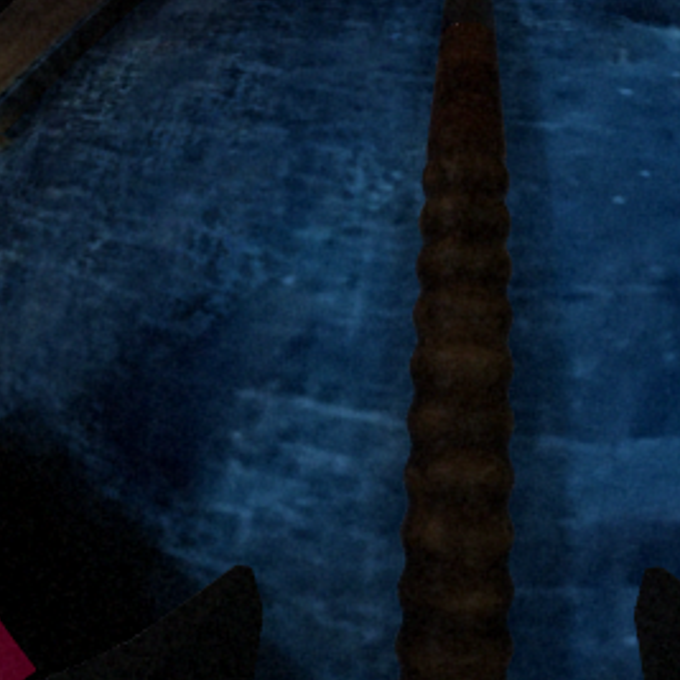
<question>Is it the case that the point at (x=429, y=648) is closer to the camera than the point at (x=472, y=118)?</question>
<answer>yes</answer>
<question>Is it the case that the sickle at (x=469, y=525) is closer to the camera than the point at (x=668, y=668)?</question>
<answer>no</answer>
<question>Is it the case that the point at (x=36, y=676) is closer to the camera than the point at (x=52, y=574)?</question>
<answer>yes</answer>
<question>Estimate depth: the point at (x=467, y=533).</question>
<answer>17.2cm</answer>
